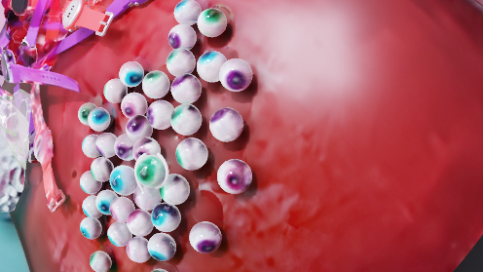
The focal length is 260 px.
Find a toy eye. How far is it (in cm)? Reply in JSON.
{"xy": [228, 178], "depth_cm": 12.8}
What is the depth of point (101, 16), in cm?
18.0
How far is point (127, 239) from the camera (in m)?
0.159
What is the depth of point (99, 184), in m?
0.179
